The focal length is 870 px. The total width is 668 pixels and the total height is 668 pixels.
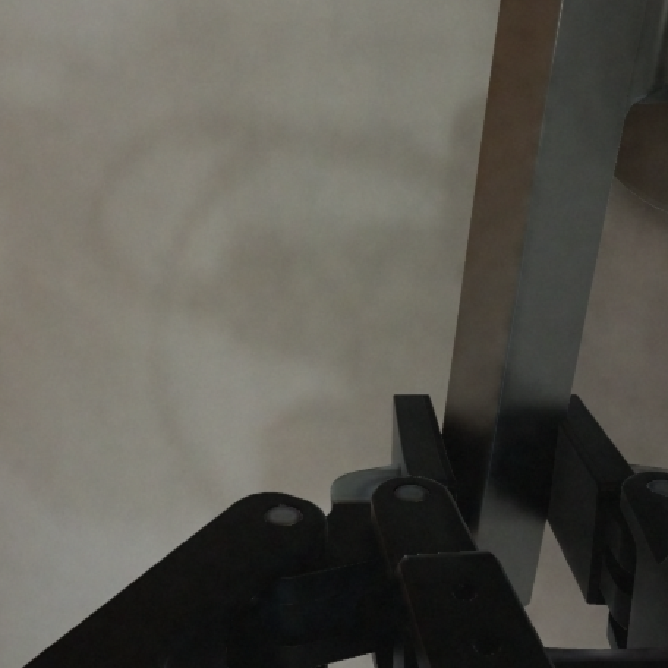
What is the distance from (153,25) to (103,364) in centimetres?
18.0

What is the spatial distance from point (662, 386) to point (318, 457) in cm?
13.9

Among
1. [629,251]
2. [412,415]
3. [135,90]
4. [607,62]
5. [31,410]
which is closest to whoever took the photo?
[607,62]

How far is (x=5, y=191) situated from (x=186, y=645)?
46.6 centimetres

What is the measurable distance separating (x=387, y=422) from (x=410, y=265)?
5.2 centimetres

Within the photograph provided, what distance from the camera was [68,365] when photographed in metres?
0.48

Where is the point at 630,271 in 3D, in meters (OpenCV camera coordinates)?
(0.065, -0.014, 0.191)

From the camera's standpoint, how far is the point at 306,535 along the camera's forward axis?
0.12m

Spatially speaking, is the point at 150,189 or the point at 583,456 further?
the point at 150,189

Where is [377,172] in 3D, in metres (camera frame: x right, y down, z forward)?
(0.012, -0.046, 0.248)

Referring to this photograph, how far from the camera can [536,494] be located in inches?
6.20

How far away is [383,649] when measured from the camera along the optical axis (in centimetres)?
12.4

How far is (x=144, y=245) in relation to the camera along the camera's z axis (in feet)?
1.24

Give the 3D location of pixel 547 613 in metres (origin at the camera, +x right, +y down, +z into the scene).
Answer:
(0.056, 0.073, 0.232)

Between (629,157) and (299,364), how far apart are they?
15.2 cm

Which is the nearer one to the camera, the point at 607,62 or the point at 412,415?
the point at 607,62

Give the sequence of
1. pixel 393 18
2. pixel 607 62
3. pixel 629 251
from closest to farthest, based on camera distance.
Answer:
pixel 607 62
pixel 629 251
pixel 393 18

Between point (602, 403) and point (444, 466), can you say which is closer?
point (444, 466)

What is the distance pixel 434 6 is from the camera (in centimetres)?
21.9

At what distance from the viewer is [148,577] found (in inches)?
4.12

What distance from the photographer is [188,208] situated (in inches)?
13.35

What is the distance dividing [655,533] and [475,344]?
41 millimetres

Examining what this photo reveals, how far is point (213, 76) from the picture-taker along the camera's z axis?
0.31m
